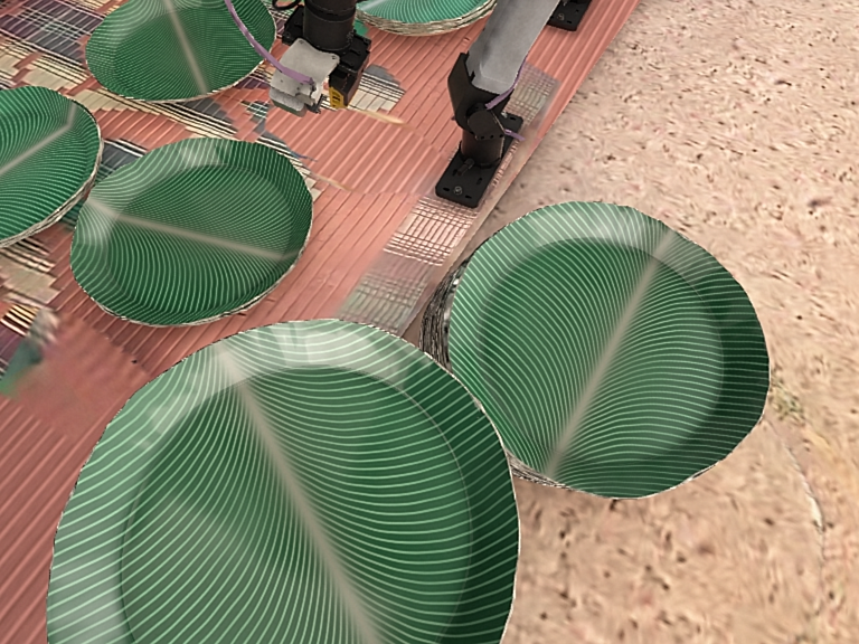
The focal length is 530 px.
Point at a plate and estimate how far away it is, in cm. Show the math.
Pixel: (137, 254)
Endpoints: (80, 287), (303, 176)
Size in pixels = √((303 - 80)² + (287 - 176)²) = 249 px
Real size ≈ 32.3 cm
Depth = focal length · real size / size in pixels = 530 · 32.3 / 249 = 68.8 cm
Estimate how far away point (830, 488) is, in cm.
59.6
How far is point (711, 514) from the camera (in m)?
0.582
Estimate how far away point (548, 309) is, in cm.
58.4
